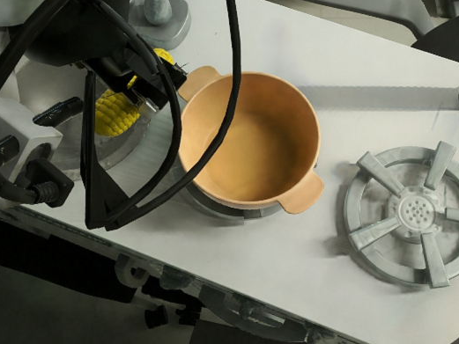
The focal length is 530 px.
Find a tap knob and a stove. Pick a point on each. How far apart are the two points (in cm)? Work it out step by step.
Tap knob: pixel (151, 7), depth ≈ 52.0 cm
Stove: pixel (419, 211), depth ≈ 48.4 cm
Difference in the image plane ≈ 32.3 cm
Depth difference = 52.0 - 48.4 = 3.6 cm
Distance = √(difference in the image plane² + depth difference²) = √(32.3² + 3.6²) = 32.5 cm
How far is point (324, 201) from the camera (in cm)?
49.9
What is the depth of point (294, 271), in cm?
47.7
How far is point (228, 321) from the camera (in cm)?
57.2
